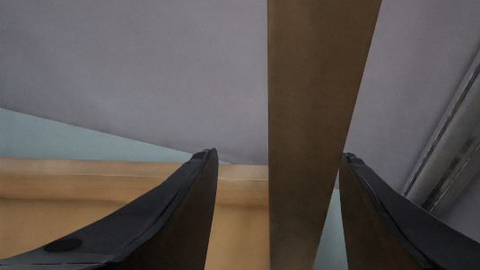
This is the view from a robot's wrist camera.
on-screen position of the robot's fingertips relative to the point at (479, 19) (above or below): below
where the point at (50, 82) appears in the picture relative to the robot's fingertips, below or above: above
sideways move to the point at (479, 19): right by 10.2 centimetres
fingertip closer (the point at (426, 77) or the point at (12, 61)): the point at (426, 77)
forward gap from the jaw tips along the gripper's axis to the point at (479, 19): 9.7 centimetres
